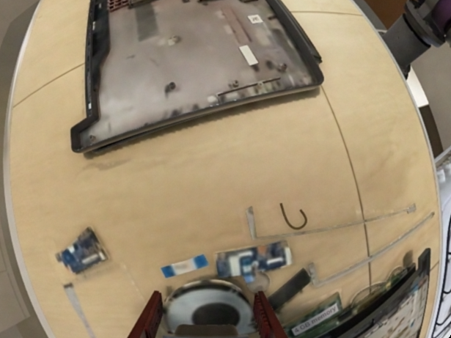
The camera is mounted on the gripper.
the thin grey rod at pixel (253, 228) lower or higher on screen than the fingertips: higher
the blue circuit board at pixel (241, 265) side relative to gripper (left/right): right
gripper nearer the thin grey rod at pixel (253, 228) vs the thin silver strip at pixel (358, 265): thin grey rod
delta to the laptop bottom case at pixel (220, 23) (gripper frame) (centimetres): 1.2 to the right, 26.1 up, 4.7 forward
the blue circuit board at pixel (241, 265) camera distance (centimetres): 15.4
